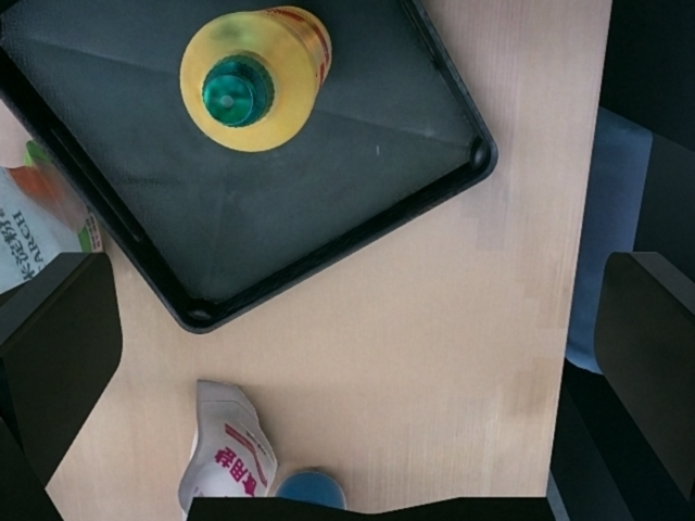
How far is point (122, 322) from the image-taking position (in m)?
0.560

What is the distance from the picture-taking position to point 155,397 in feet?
1.931

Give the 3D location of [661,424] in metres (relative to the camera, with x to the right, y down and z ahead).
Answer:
(0.045, 0.023, 0.093)

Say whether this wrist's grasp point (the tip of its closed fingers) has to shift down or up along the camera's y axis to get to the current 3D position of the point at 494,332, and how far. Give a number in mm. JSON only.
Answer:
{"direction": "down", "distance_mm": 56}

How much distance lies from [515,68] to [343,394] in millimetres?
306

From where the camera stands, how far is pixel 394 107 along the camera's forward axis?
1.578 ft

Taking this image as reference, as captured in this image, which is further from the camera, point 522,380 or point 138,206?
point 522,380

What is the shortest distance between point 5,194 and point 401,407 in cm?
35.9

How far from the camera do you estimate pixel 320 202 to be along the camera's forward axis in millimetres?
510

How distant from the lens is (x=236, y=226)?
20.44 inches

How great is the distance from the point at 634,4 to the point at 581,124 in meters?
0.299

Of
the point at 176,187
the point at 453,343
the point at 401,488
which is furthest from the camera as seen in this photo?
the point at 401,488

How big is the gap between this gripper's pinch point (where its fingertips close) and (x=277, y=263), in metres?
0.412

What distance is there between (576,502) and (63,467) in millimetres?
598

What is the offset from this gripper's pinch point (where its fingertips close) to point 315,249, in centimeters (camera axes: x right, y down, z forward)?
(-2.8, -1.4, 40.2)

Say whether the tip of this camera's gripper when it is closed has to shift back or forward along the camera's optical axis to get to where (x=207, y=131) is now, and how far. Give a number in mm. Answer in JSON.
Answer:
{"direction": "forward", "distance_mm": 177}

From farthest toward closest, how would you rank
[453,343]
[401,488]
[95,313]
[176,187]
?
[401,488] → [453,343] → [176,187] → [95,313]

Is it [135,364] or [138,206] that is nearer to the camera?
[138,206]

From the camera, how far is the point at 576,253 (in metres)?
0.526

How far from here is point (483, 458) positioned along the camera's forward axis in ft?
1.986

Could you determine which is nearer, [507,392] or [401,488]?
[507,392]

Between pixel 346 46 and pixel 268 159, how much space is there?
10.1cm

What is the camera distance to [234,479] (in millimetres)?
500

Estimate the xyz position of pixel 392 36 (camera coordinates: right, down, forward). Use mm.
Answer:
(32, -158, 462)

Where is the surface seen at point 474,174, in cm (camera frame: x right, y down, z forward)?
(9.1, -6.2, 47.2)

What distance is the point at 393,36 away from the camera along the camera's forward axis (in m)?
0.462

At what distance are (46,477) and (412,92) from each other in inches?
16.74
